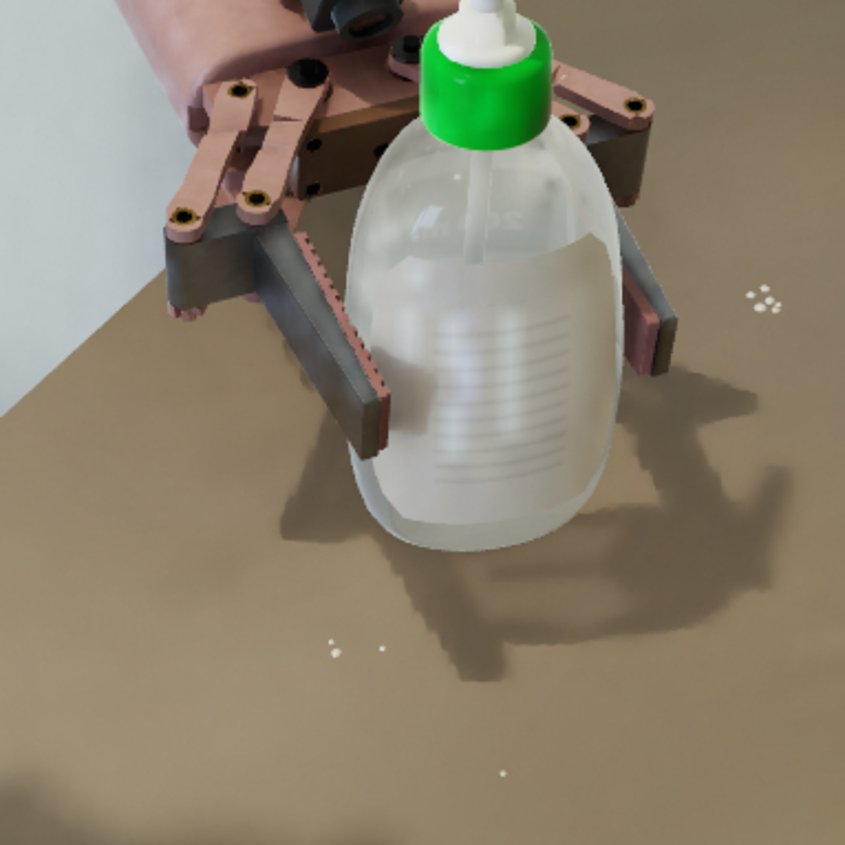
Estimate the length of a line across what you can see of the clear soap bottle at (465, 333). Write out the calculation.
True span ≈ 6.3 cm
Endpoints: (357, 335), (621, 331)
Span in pixels = sqrt((621 - 357)^2 + (335 - 331)^2) = 264 px
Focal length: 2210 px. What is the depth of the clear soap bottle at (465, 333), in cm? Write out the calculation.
Distance = focal length * true span / span in pixels = 2210 * 6.3 / 264 = 52.7 cm
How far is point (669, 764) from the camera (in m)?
0.539
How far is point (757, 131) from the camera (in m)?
0.736
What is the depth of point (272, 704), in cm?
55.6
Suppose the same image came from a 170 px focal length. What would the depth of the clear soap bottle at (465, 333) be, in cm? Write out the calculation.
Distance = focal length * true span / span in pixels = 170 * 6.3 / 264 = 4.1 cm
